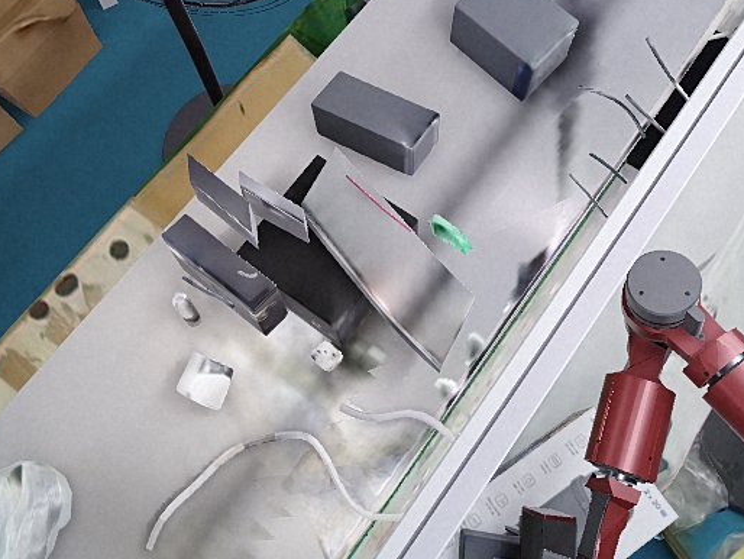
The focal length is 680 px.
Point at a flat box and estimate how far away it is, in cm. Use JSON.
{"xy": [343, 217], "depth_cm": 71.6}
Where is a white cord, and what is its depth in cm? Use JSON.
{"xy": [313, 442], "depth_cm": 72.5}
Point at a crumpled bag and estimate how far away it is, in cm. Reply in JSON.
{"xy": [3, 556], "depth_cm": 60.0}
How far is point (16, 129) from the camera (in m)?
2.210
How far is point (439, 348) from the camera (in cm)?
66.8
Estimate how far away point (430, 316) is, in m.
0.679
